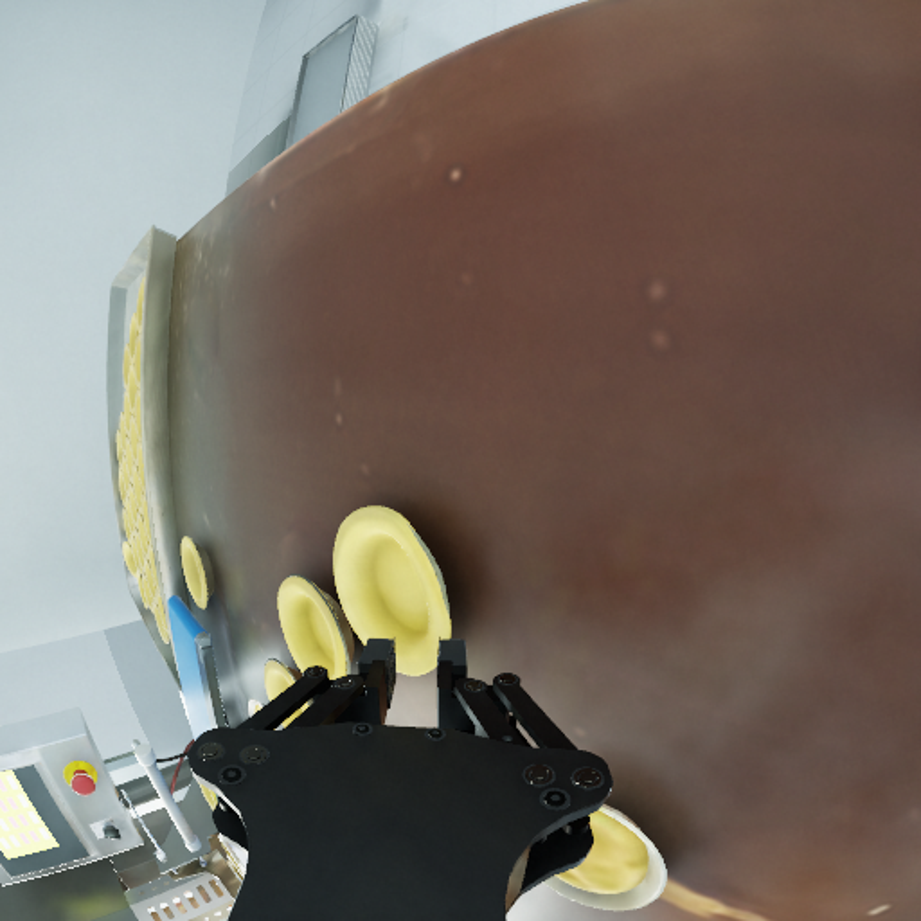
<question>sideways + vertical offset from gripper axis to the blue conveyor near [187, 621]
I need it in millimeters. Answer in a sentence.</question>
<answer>The gripper should go 258 mm to the left and 130 mm down.</answer>
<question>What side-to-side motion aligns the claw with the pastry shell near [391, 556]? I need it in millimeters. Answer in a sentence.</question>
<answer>The off-center distance of the pastry shell near [391, 556] from the gripper centerline is 17 mm to the left.</answer>
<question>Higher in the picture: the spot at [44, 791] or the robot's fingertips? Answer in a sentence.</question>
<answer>In the picture, the robot's fingertips appear higher than the spot at [44, 791].</answer>
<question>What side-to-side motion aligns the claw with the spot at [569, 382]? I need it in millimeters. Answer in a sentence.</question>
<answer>The off-center distance of the spot at [569, 382] from the gripper centerline is 49 mm to the right.</answer>
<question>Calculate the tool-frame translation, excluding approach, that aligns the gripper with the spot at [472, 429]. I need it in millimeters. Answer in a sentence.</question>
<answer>Move the gripper 19 mm to the right and 73 mm up.</answer>
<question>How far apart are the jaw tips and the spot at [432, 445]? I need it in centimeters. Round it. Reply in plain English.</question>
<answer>Straight-line range from the fingertips to the spot at [432, 445]: 8 cm.</answer>
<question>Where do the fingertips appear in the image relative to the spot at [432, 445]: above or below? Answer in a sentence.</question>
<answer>In the image, the fingertips are below the spot at [432, 445].</answer>
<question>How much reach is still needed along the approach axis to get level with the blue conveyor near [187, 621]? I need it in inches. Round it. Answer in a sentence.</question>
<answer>The forward offset of the blue conveyor near [187, 621] from the gripper's fingertips along the gripper's axis is 9 in.</answer>
